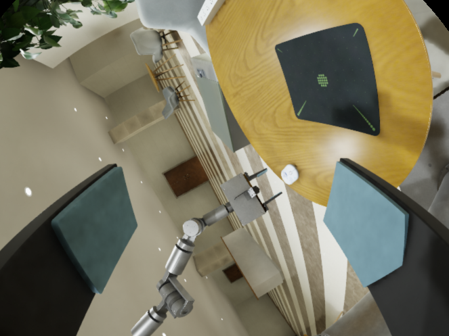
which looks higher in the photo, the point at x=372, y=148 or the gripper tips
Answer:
the point at x=372, y=148
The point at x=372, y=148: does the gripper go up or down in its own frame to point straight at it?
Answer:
down
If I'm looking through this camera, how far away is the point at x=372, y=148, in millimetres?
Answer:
about 283 millimetres
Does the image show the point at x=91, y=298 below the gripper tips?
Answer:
yep
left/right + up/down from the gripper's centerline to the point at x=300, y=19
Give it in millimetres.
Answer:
right by 149 millimetres and up by 223 millimetres
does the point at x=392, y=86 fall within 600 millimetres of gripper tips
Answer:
yep
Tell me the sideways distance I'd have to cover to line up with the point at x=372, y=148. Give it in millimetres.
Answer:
right by 287 millimetres
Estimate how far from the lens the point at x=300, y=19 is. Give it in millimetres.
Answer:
about 246 millimetres
